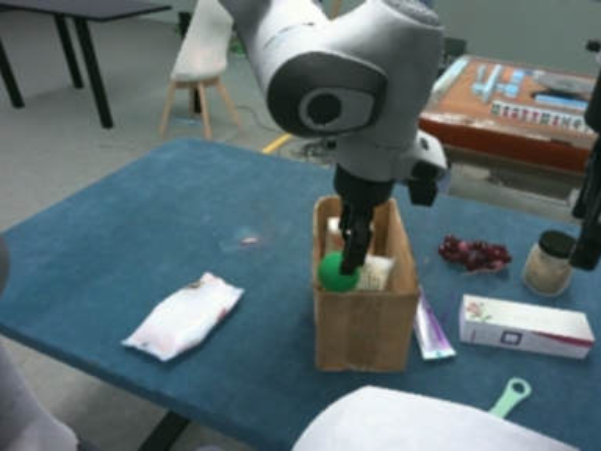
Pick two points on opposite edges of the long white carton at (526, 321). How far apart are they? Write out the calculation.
True size: about 7.1 cm
Edge pixels: (523, 350), (529, 305)
Apparent size = sqrt((529 - 523)^2 + (350 - 305)^2) = 45 px
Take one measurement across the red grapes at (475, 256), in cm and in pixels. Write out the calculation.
True size: about 13.1 cm
Edge pixels: (438, 249), (506, 263)
Apparent size = sqrt((506 - 438)^2 + (263 - 249)^2) = 69 px
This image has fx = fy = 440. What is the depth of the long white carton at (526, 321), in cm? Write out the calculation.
Distance from the camera = focal length * true size / apparent size = 440 * 7.1 / 45 = 69.4 cm
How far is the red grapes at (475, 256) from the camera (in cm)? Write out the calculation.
Distance from the camera = focal length * true size / apparent size = 440 * 13.1 / 69 = 83.5 cm
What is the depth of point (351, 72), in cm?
38.6
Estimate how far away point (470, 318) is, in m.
0.682
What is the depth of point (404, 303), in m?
0.562
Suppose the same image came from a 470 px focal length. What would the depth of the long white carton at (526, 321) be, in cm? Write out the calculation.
Distance from the camera = focal length * true size / apparent size = 470 * 7.1 / 45 = 74.2 cm
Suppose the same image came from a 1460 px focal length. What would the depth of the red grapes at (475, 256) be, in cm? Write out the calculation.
Distance from the camera = focal length * true size / apparent size = 1460 * 13.1 / 69 = 277.2 cm
